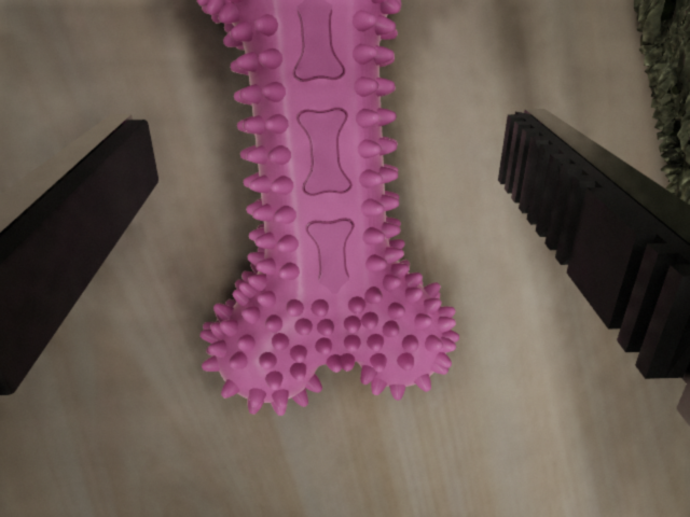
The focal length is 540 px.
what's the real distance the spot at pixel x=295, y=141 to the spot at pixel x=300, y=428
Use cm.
roughly 8.6 centimetres

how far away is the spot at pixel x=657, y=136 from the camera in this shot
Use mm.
roughly 147 millimetres

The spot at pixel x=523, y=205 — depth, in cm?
roughly 8.6 centimetres

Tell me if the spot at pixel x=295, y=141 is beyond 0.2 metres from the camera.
no

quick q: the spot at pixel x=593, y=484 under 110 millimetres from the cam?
no

